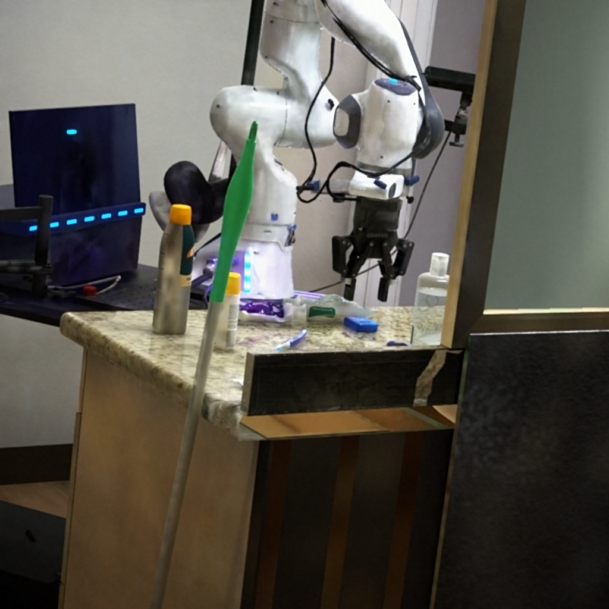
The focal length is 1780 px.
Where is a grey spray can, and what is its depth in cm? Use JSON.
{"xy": [170, 250], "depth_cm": 266.0}
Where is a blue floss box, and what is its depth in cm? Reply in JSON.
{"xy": [352, 323], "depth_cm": 286.6}
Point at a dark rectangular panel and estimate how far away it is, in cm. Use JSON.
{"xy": [84, 188], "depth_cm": 355.1}
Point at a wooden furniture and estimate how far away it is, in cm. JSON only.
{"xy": [77, 433], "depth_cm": 278.5}
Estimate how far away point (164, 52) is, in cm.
447.4
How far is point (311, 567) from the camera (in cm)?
241.9
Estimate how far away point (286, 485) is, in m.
2.370
